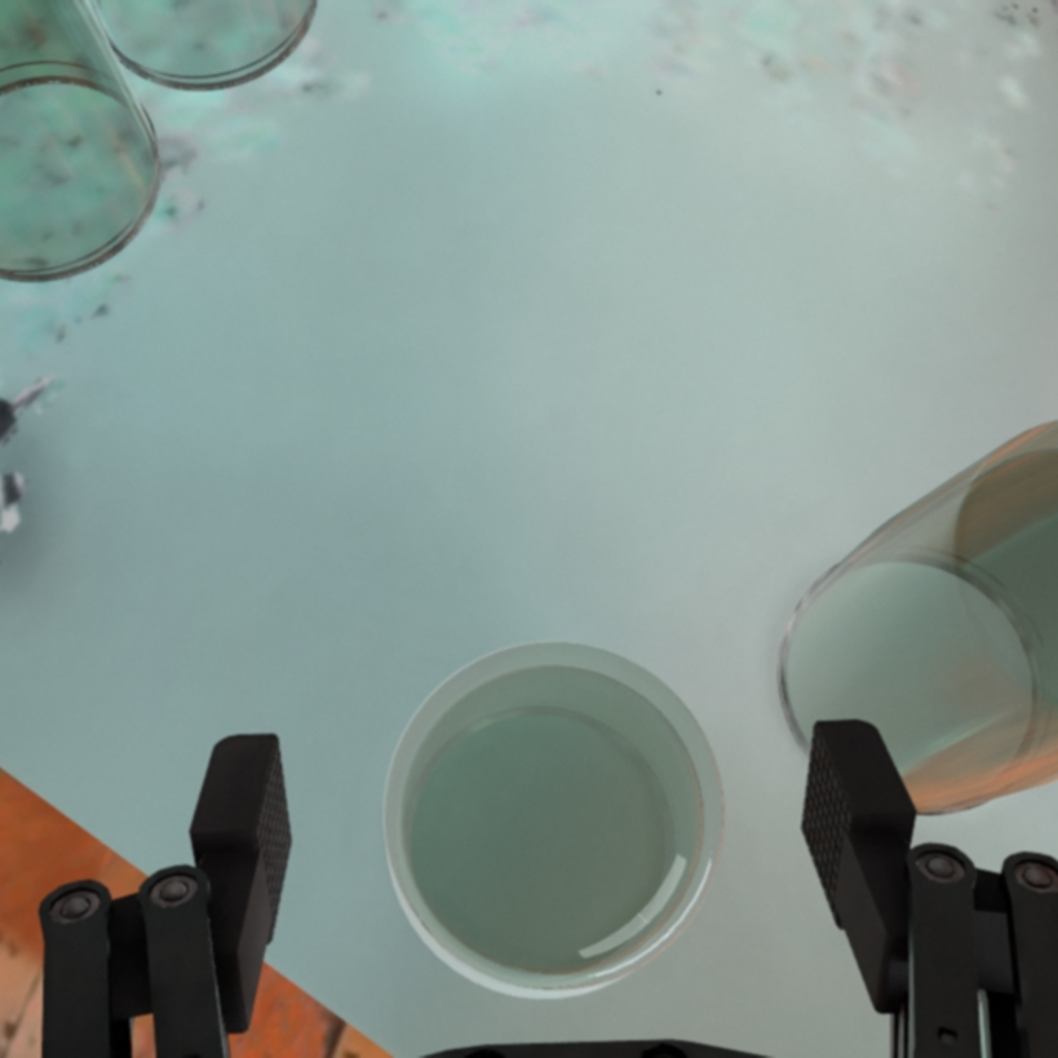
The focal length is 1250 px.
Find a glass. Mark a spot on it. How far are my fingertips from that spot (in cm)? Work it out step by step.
Where the fingertips would meet: at (548, 790), depth: about 16.2 cm
Glass: at (518, 802), depth: about 18.7 cm
Ahead = object depth - fingertip depth = 18.7 - 16.2 = 2.5 cm
Right of the fingertips: about -0.4 cm
Down from the fingertips: about 0.7 cm
Total distance = sqrt(ahead^2 + right^2 + down^2) = sqrt(2.5^2 + (-0.4)^2 + 0.7^2) = 2.6 cm
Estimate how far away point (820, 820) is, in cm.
15.9
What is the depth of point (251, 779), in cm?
15.1
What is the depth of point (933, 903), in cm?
13.2
